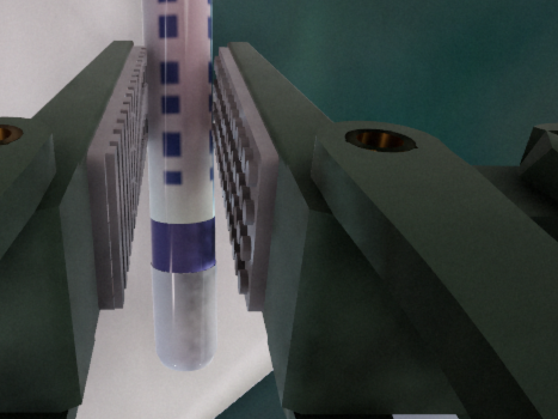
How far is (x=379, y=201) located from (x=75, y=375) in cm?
3.5

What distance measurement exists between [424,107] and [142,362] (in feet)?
0.48

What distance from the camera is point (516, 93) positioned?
0.786 ft

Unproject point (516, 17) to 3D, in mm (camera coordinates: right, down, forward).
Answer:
(93, -78, 230)

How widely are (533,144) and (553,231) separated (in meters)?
0.01

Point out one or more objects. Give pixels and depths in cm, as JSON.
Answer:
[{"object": "white marker pen", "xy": [190, 246], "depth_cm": 12.1}]

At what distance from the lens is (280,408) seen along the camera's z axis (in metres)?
0.22

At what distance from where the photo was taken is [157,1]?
10.9 cm

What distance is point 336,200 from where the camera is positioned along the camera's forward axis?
0.04 meters

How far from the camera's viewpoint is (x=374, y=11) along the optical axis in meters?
0.20

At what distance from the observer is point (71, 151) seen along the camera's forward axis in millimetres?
51

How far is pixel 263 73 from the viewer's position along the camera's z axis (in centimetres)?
8.9

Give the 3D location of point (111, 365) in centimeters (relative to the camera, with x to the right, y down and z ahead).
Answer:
(-5.5, 5.1, 15.8)

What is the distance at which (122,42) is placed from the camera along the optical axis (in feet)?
0.35

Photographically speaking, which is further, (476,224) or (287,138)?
(287,138)
